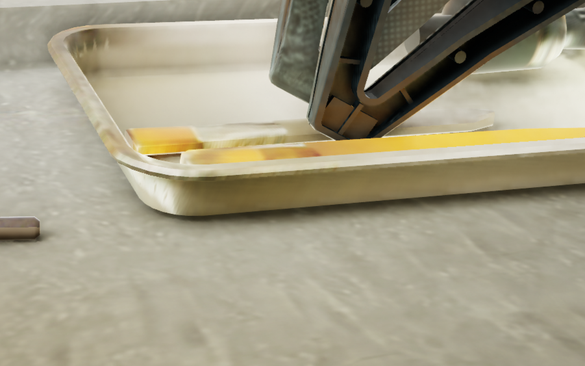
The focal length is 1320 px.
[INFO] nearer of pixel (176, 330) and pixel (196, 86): Pixel (176, 330)
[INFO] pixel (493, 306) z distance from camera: 24 centimetres
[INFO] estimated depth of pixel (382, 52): 31 centimetres
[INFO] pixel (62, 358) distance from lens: 21 centimetres
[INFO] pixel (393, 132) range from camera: 30 centimetres
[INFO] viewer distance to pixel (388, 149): 27 centimetres
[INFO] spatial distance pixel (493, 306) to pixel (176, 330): 6 centimetres
